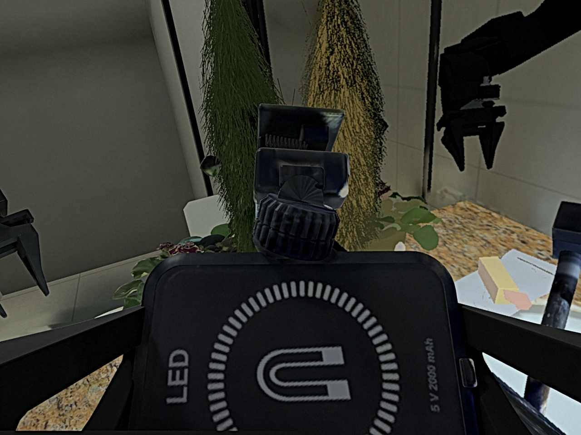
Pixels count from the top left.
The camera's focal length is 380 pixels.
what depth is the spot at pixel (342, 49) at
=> 12.8in.
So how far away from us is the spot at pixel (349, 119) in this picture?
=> 13.7in.
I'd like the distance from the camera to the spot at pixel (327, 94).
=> 14.6in.
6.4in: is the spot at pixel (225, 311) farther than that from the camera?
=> Nope.
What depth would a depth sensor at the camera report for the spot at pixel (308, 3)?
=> 14.1in.
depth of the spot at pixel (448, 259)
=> 10.8in.
